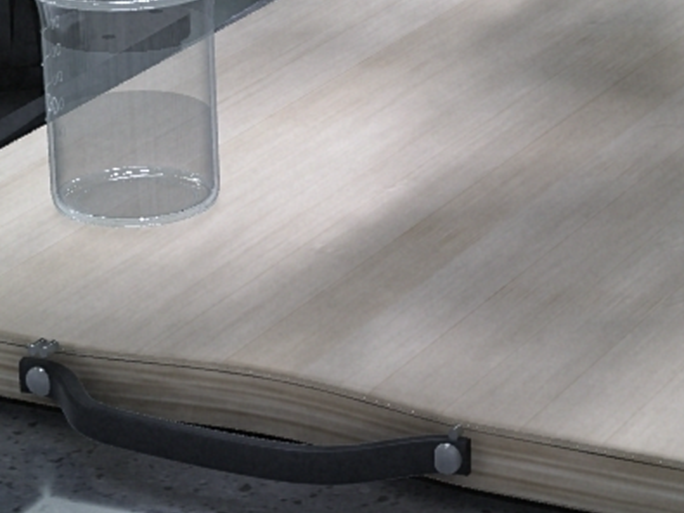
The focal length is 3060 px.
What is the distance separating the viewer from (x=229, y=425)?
26.75 inches

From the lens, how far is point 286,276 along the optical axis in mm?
722

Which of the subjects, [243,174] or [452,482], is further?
[243,174]

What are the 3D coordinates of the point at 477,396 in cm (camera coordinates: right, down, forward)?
(2.9, 3.0, 65.4)

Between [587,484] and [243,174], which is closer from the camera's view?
[587,484]

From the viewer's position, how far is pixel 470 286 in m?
0.713

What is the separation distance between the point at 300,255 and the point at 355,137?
0.288 ft

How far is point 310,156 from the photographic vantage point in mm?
802

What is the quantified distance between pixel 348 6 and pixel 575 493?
1.065ft

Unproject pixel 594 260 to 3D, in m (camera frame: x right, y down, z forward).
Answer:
(0.060, 0.001, 0.726)

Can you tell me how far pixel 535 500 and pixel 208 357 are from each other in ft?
0.275

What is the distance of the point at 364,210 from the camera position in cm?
76.3

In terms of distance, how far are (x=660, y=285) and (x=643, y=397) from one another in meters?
0.065

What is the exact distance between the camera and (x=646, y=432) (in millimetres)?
634

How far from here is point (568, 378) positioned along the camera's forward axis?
2.169 feet

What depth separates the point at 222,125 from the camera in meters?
0.827

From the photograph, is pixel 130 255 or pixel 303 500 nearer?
pixel 303 500
